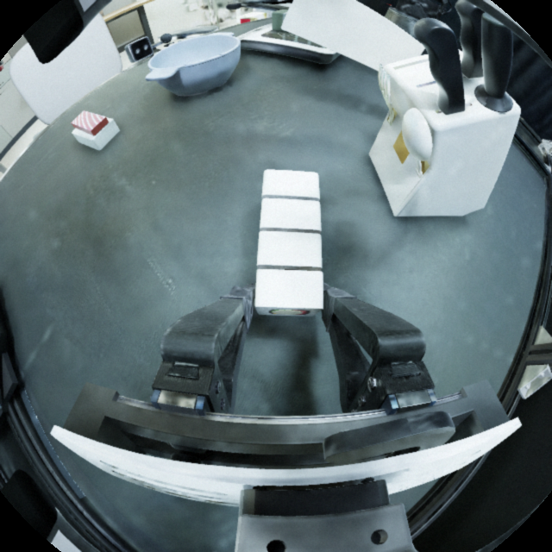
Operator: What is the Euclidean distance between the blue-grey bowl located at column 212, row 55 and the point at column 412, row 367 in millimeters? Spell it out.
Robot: four hundred fourteen millimetres
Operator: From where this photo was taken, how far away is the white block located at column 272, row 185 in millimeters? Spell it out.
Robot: one hundred forty-eight millimetres
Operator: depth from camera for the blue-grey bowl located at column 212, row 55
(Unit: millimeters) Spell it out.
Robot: two hundred thirty-eight millimetres
